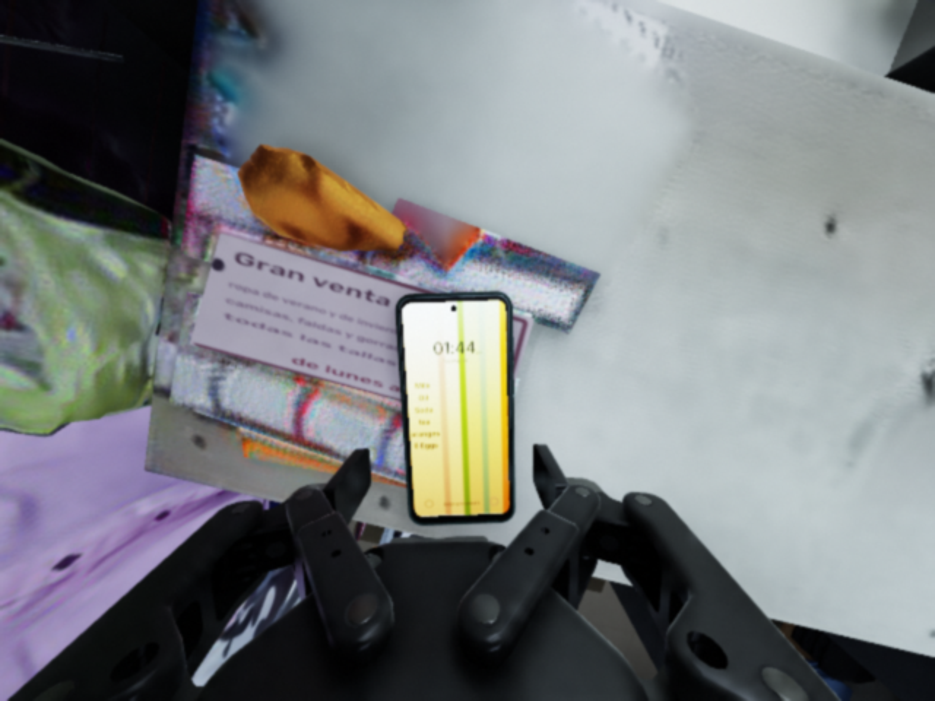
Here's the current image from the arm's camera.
### Required end-effector translation to the surface at <465, 424>?
Shift 0.007 metres right, 0.002 metres up and 0.036 metres forward.

### Required end-effector translation to the surface at <124, 327>?
Shift 0.220 metres left, 0.071 metres up and 0.032 metres forward.

### Required end-effector translation to the surface at <294, 397>?
Shift 0.120 metres left, 0.018 metres up and 0.046 metres forward.

### would 0.08 metres of forward travel leave the gripper short of the smartphone at pixel <476, 450>
Return a boolean.
false

### Relative to the gripper, how far over to the left or right is the smartphone at pixel <476, 450>?
0.015 metres right, approximately.

